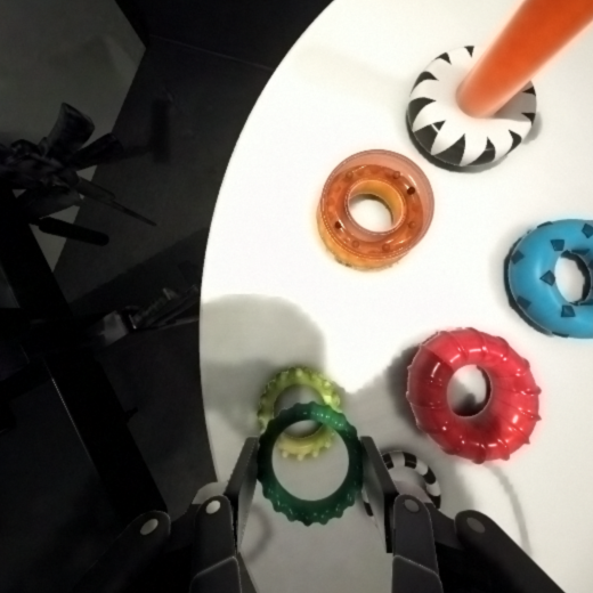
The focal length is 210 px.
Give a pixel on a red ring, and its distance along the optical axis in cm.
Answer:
(446,356), 15.7 cm

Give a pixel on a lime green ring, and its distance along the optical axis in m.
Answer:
[310,376], 0.176 m

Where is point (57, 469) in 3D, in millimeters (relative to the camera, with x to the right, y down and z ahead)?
(-188, 132, 196)

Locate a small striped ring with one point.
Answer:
[403,456]

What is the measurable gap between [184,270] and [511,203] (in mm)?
1262

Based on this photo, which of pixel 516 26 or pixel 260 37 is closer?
pixel 516 26

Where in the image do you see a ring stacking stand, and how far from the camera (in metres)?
(446, 118), 0.151 metres

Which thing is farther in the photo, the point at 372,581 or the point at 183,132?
the point at 183,132

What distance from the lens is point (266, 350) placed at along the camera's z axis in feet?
0.620

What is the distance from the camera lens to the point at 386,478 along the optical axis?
10.0 centimetres

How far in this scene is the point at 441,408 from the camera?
0.516 ft

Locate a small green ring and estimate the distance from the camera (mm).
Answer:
(302, 508), 129 mm

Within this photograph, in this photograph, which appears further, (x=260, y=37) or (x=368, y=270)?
(x=260, y=37)

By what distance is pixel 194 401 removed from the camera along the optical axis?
132.3 cm

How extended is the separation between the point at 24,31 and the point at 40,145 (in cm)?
142.7

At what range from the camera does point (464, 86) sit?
0.140 m

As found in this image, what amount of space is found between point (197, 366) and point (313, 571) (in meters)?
1.271

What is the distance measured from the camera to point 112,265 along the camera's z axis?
131.2 centimetres

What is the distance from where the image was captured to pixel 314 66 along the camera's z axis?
0.176 metres

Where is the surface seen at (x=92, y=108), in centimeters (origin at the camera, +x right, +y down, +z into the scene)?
(-117.7, -109.9, 114.0)

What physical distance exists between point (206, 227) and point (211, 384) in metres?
1.286

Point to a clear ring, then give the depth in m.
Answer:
(396, 242), 0.137 m

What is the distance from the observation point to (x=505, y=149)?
0.499ft
